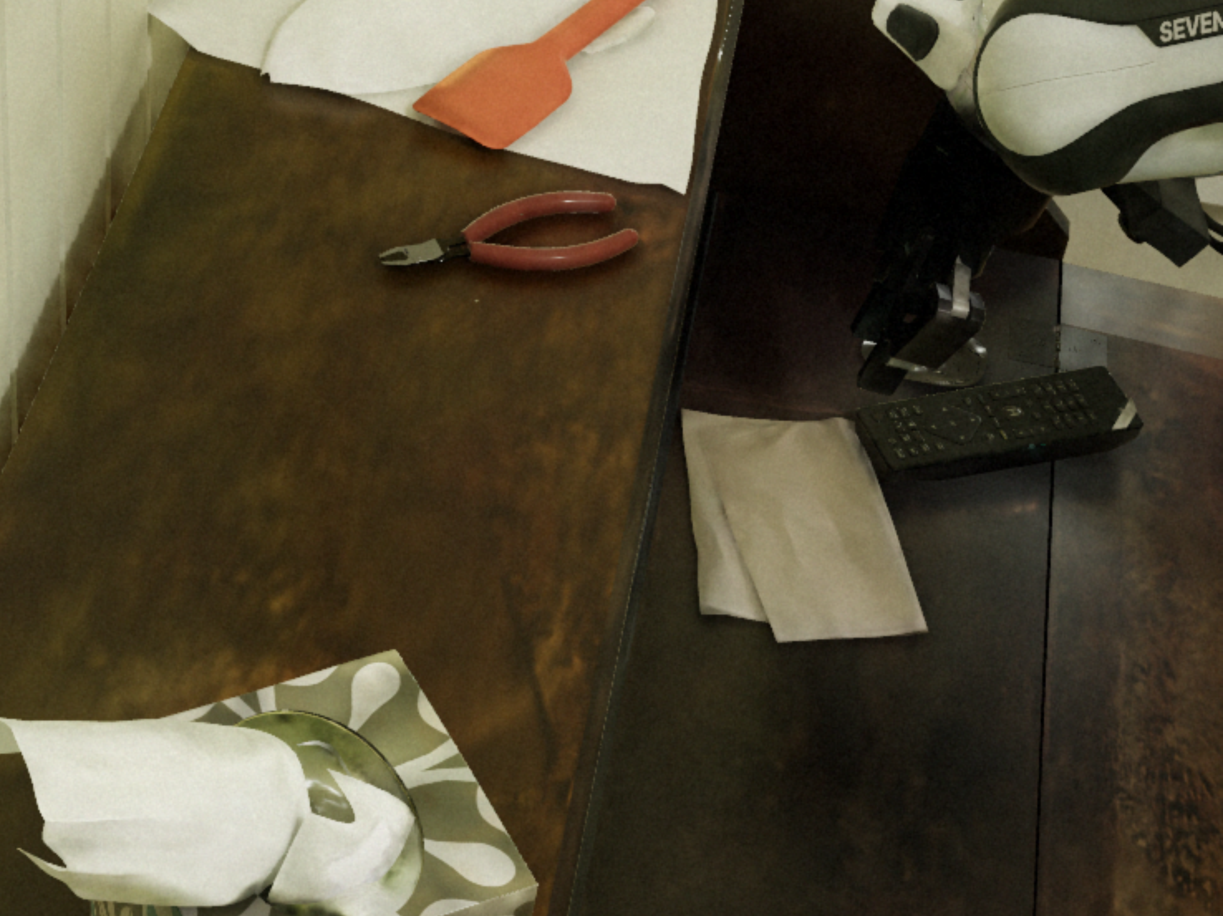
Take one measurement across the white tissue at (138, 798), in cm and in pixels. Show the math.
Actual span ≈ 5.8 cm
Endpoints: (137, 904), (140, 718)
Span in the image = √((140 − 137)² + (904 − 718)²) = 186 px
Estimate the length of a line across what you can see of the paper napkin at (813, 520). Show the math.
Actual span ≈ 11.5 cm
Endpoints: (694, 532), (889, 513)
Span in the image = √((889 − 694)² + (532 − 513)²) = 196 px
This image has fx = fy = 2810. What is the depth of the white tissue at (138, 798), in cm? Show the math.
Distance = focal length × actual span / span in the image = 2810 × 5.8 / 186 = 87.6 cm
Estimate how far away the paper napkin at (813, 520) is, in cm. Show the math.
Distance = focal length × actual span / span in the image = 2810 × 11.5 / 196 = 164.9 cm
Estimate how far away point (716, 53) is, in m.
1.469
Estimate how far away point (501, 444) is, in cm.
124.1
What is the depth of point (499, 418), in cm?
125.4
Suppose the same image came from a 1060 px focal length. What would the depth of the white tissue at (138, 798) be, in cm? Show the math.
Distance = focal length × actual span / span in the image = 1060 × 5.8 / 186 = 33.1 cm
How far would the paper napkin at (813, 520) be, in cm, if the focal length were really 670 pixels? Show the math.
Distance = focal length × actual span / span in the image = 670 × 11.5 / 196 = 39.3 cm
